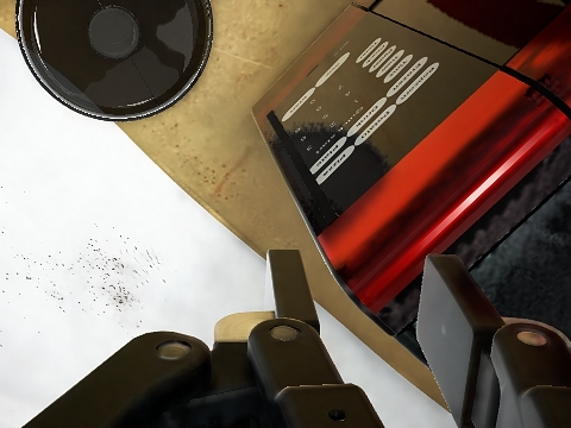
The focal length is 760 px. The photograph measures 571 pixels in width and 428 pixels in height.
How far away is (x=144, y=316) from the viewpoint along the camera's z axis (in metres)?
0.56

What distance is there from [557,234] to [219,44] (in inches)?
11.83

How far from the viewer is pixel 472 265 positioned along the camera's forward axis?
25.9 centimetres

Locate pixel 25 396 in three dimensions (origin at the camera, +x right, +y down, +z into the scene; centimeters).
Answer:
(-19.7, 13.8, 56.9)

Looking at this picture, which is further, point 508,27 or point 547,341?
point 508,27

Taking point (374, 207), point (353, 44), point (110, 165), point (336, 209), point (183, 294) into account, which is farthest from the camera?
point (183, 294)

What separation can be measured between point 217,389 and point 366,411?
0.095ft

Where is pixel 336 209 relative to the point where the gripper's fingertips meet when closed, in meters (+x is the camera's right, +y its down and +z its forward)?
(0.003, -0.019, 0.119)

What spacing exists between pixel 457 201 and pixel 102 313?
36.7 centimetres

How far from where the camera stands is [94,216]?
0.53 meters

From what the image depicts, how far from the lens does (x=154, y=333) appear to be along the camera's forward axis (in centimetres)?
12.1

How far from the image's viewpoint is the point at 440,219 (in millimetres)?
251

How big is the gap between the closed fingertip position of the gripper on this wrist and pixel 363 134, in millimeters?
157

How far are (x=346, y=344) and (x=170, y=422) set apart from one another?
1.612 feet

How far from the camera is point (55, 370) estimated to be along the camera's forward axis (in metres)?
0.56

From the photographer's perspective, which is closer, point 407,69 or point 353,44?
point 407,69

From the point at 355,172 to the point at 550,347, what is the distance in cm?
18.1

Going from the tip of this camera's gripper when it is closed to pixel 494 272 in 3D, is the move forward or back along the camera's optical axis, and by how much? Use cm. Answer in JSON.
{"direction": "forward", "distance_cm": 8.5}

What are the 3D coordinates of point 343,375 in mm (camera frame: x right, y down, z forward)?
(46, 129, 607)

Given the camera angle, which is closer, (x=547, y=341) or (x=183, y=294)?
(x=547, y=341)

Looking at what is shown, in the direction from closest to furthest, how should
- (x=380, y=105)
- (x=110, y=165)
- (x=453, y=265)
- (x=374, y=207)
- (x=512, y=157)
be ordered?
(x=453, y=265)
(x=512, y=157)
(x=374, y=207)
(x=380, y=105)
(x=110, y=165)

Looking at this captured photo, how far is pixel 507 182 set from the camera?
0.811 ft

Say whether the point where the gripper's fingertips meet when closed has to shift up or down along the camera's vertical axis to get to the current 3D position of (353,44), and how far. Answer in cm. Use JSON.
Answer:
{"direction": "up", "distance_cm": 11.0}

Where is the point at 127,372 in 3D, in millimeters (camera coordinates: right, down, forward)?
(-23, 23, 110)

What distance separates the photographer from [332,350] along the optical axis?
0.60 metres

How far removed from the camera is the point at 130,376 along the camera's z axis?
109mm

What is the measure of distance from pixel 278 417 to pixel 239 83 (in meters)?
0.42
